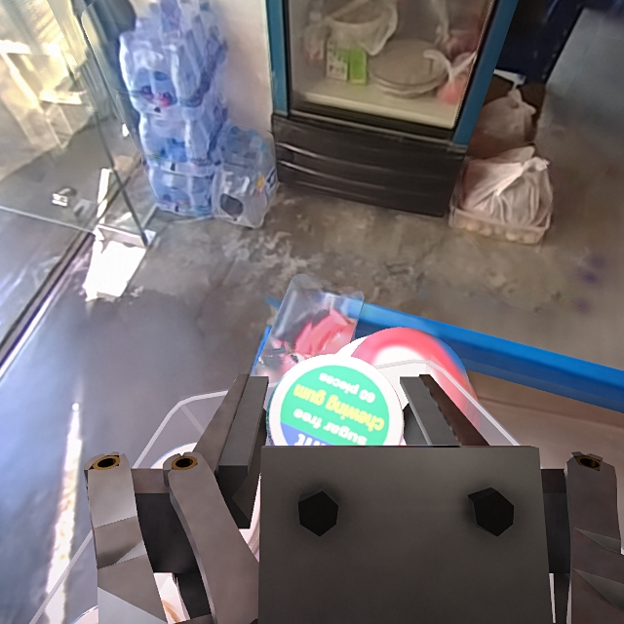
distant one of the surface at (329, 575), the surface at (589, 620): The surface at (589, 620).
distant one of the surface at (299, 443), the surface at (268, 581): The surface at (299, 443).
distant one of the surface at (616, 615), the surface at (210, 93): The surface at (210, 93).
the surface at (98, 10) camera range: 1.10 m.
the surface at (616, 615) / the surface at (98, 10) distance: 1.38 m.
